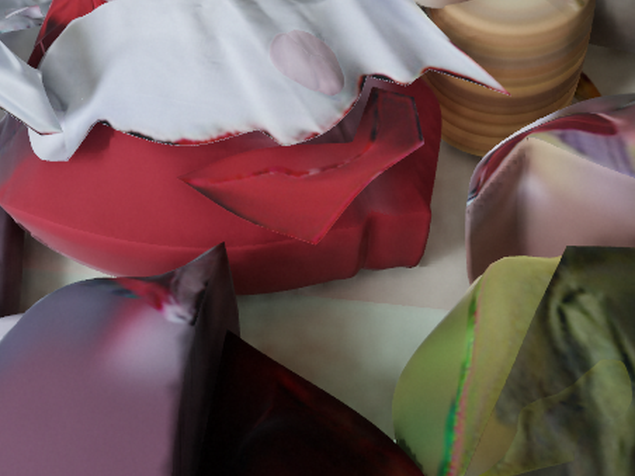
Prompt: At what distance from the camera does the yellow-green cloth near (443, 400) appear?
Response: 0.532 metres

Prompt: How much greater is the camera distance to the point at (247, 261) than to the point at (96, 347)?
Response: 0.138 metres

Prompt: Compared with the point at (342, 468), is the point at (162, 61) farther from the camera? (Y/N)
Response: Y

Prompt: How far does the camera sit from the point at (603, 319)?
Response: 0.524 metres

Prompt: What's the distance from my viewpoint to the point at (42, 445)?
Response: 0.491 metres

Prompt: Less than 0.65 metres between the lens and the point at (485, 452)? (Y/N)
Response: Y

